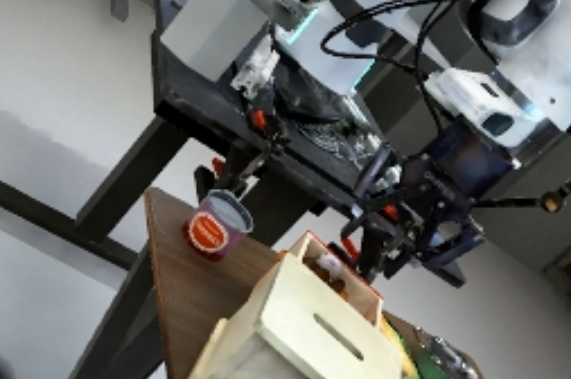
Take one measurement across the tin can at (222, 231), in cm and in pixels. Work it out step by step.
Physical size: about 6.0 cm
Opposite edges: (198, 207), (236, 245)
Size in the image = sqrt((236 - 198)^2 + (245 - 207)^2) = 54 px
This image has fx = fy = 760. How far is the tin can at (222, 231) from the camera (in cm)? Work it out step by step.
Distance from the camera = focal length * physical size / size in the image = 760 * 6.0 / 54 = 84.4 cm
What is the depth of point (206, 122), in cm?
100.6
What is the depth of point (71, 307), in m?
1.80
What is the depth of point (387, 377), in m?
0.67
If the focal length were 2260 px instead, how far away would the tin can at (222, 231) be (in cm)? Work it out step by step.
Distance from the camera = focal length * physical size / size in the image = 2260 * 6.0 / 54 = 251.1 cm
